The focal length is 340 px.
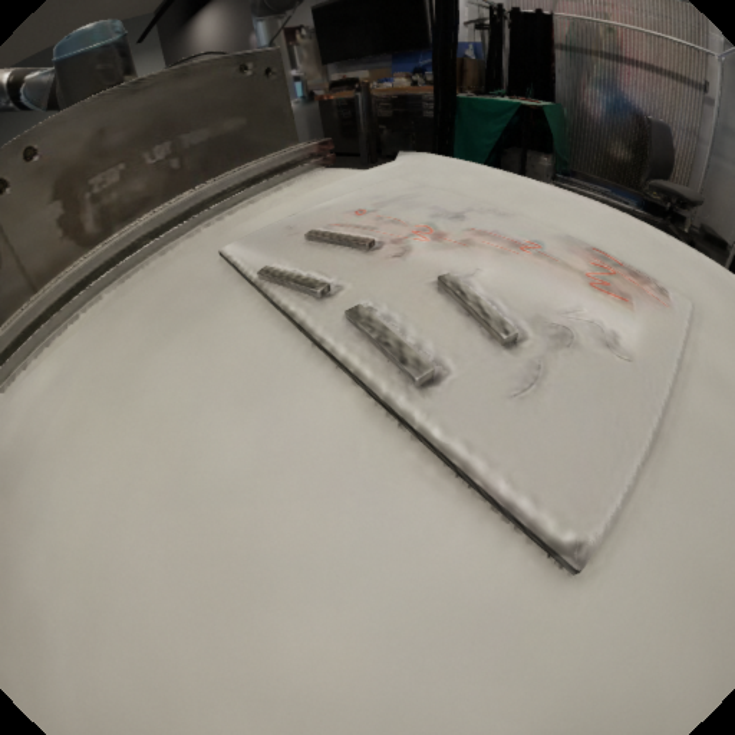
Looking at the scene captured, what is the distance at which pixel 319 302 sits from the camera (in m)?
0.176

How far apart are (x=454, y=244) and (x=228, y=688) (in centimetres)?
24.9

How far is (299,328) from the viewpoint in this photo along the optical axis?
0.168 m

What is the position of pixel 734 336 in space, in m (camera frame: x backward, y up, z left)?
(-0.127, 0.021, -0.246)

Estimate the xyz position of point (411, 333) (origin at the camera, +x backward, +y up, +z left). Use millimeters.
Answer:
(-151, 15, -20)

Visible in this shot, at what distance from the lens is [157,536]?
4.04 inches

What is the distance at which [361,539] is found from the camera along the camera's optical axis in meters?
0.099

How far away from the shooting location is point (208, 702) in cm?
6.0

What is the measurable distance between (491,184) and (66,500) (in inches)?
16.17

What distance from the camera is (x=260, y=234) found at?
0.254 metres

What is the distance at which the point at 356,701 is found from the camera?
0.206 feet

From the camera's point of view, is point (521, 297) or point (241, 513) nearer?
point (241, 513)

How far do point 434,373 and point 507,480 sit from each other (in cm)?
5.2

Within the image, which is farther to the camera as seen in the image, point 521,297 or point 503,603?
point 521,297

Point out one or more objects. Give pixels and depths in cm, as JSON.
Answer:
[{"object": "small whiteboard", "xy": [537, 450], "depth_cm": 10.5}, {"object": "grey strip", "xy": [474, 305], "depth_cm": 15.2}]

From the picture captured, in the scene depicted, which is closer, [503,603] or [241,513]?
[503,603]

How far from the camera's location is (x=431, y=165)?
0.325 meters

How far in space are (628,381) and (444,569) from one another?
0.110 m
